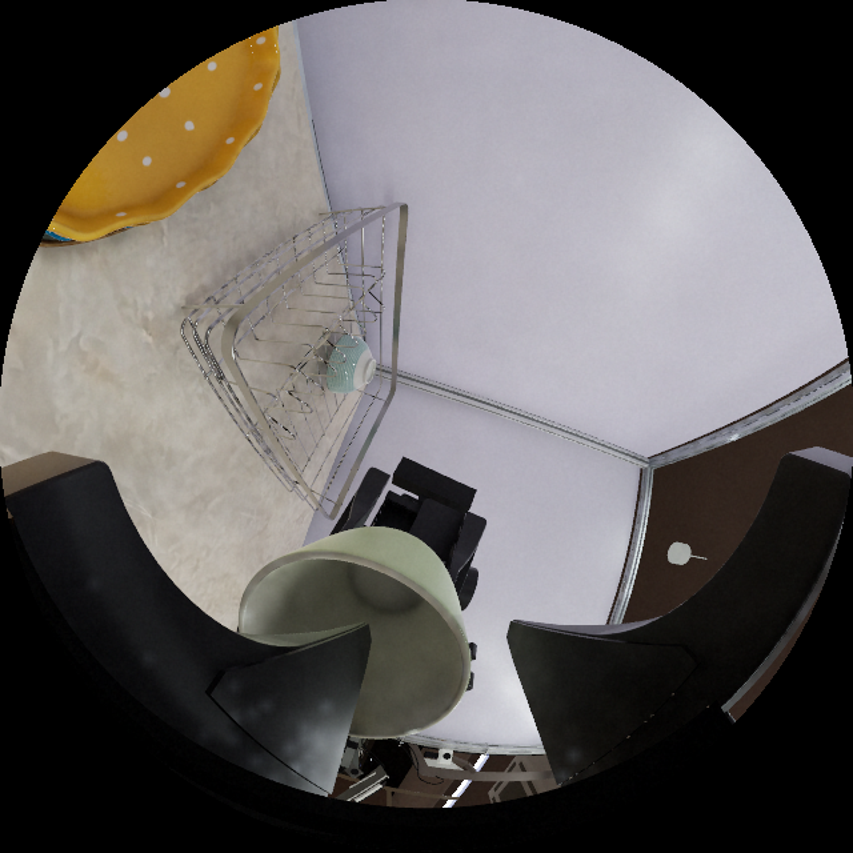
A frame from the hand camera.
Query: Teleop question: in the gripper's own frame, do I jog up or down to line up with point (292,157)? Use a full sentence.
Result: In the gripper's frame, pointing straight at point (292,157) requires the gripper to move up.
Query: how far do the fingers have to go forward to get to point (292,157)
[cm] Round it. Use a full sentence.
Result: Projected onto the approach axis, the distance from the fingertips to point (292,157) comes to 17 centimeters.
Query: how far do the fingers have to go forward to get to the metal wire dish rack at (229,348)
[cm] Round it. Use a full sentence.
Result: Projected onto the approach axis, the distance from the fingertips to the metal wire dish rack at (229,348) comes to 7 centimeters.
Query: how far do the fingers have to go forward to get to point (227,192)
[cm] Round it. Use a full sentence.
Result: Projected onto the approach axis, the distance from the fingertips to point (227,192) comes to 12 centimeters.
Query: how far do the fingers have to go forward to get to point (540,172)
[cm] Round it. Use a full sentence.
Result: Projected onto the approach axis, the distance from the fingertips to point (540,172) comes to 21 centimeters.
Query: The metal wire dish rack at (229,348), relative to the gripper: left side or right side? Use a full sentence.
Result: To bring the tool in line with the metal wire dish rack at (229,348), nudge it left.
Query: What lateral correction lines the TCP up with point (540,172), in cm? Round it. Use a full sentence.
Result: For the fingers to line up with point (540,172), the hand should shift 13 centimeters to the right.
